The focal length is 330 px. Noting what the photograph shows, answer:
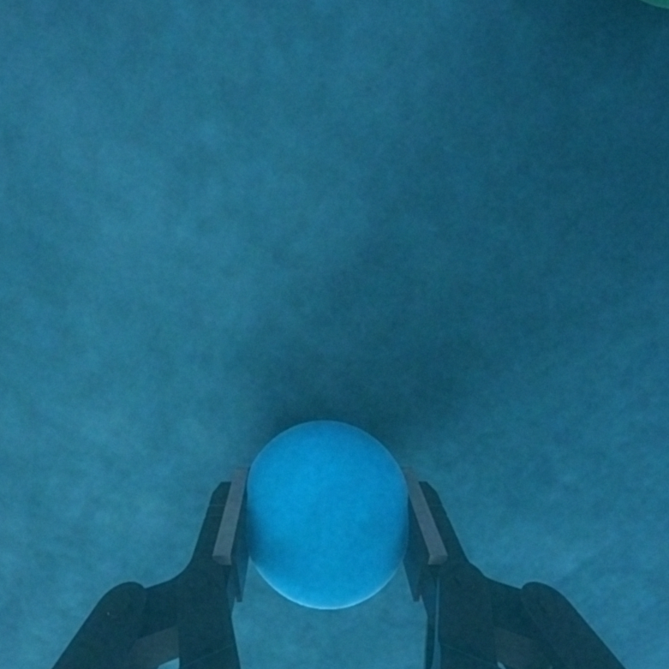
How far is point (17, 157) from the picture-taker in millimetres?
101

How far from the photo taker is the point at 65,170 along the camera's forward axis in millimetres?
104

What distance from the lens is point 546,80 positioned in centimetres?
11.1

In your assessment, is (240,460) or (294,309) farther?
(240,460)

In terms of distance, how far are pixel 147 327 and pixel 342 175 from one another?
0.296 feet

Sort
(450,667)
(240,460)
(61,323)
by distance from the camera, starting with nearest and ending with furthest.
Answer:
(450,667) < (61,323) < (240,460)

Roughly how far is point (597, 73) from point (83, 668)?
0.20 meters

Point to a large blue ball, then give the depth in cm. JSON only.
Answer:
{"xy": [311, 505], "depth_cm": 9.5}

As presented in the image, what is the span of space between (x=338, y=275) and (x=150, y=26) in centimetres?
8.9

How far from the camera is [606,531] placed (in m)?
0.18

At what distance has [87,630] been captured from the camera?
0.222 feet

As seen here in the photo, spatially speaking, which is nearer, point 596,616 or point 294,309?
point 294,309

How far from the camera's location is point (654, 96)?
0.12 metres

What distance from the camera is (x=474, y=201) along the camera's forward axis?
12.1cm

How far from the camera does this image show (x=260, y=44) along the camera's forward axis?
100 millimetres

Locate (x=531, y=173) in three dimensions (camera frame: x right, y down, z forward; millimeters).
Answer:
(63, -51, 120)

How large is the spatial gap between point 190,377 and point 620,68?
17.3 centimetres

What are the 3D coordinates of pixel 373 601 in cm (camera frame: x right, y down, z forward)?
(2.2, 16.1, 19.3)
